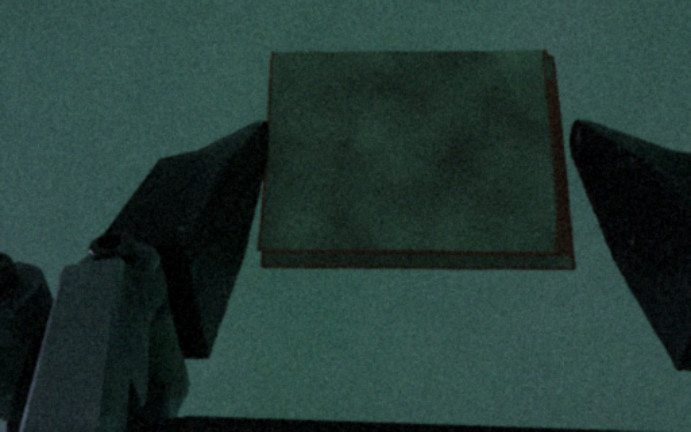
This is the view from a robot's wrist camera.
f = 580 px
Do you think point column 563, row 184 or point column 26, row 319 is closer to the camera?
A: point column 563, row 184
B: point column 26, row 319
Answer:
B
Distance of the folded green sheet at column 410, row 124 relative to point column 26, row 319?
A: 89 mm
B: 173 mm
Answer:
A
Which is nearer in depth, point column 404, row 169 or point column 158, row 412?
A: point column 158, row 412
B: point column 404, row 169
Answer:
A
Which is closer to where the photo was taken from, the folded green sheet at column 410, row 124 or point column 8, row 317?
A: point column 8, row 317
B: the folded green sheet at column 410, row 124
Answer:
A
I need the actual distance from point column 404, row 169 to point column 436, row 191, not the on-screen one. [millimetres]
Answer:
9 mm.
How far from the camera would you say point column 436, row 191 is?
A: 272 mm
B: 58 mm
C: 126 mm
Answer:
C
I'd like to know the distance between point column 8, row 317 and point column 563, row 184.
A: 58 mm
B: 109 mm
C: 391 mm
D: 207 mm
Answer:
B
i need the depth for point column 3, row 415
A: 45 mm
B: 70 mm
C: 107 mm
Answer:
B
